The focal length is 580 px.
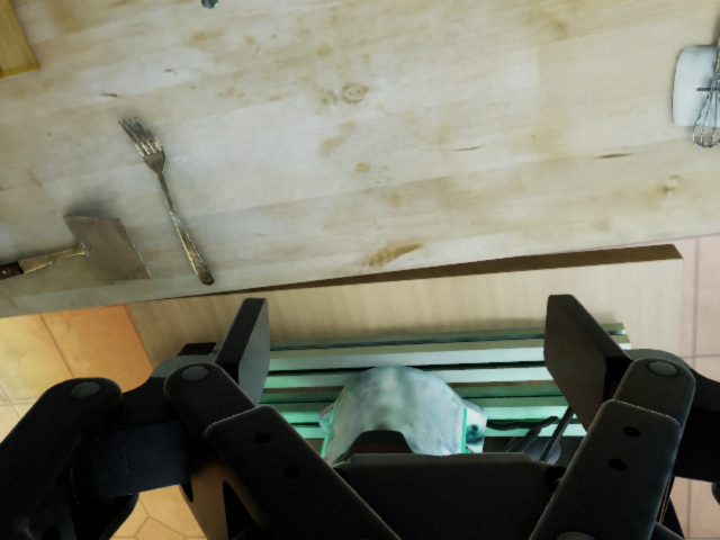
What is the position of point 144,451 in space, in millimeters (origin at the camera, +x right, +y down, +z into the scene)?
(-40, 34, 109)

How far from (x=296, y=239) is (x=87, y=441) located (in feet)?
1.71

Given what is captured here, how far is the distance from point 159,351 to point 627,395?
69.3 cm

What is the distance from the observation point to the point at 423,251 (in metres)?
0.60

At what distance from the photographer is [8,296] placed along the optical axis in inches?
28.55

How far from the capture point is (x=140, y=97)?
1.874 ft

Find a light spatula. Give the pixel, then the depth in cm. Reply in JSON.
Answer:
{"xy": [686, 74], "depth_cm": 47.5}

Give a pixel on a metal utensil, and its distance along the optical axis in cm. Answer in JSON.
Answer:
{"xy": [158, 159], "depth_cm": 59.4}

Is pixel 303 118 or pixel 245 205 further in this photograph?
pixel 245 205

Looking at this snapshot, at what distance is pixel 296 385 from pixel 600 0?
1.564 feet

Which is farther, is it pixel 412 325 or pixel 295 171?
pixel 412 325

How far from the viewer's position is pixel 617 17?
468 mm

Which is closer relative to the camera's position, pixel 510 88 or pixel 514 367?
pixel 510 88

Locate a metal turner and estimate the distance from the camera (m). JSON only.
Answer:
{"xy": [119, 261], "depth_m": 0.626}

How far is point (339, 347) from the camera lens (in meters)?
0.66

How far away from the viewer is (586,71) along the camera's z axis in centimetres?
49.0

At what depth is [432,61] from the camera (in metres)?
0.51

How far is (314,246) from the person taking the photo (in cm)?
61.6

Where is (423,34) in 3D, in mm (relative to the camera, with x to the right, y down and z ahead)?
(54, -202, 499)

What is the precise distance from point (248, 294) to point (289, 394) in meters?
0.14

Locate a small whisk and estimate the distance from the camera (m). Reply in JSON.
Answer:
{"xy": [718, 72], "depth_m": 0.465}
